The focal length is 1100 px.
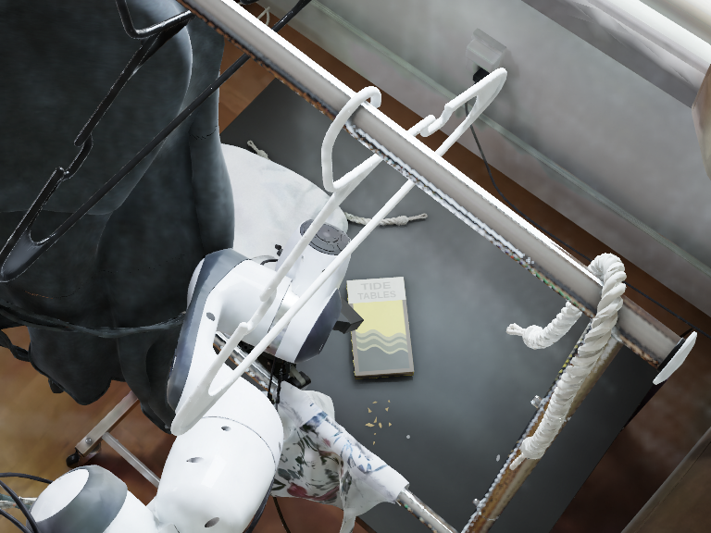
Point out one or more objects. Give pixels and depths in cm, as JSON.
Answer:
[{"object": "white rope", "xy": [583, 367], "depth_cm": 65.9}, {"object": "white clothes hanger", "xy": [197, 398], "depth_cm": 81.6}, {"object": "black clothes hanger", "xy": [21, 249], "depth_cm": 87.7}]

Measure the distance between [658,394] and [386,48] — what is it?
982mm

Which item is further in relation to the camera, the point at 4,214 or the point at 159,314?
the point at 159,314

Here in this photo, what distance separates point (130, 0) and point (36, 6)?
8.0 centimetres

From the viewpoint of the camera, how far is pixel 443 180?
2.247ft

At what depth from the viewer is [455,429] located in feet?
6.074

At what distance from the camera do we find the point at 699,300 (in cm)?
241.8

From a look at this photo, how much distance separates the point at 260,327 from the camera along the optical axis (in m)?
1.332

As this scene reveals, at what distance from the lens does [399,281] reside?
194.1cm

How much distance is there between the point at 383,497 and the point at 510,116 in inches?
47.96

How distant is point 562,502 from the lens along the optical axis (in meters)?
1.806

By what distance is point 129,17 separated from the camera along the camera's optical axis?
2.593 feet

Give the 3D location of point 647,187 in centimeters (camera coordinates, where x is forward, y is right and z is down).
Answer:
(226.6, 60.0, -16.3)

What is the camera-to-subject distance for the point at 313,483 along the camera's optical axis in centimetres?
155.1

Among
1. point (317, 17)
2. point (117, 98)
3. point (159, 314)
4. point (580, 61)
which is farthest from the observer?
point (317, 17)

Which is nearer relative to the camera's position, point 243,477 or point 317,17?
point 243,477

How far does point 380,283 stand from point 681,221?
725 mm

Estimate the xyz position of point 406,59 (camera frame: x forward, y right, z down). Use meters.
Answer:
(2.520, 0.117, -0.472)
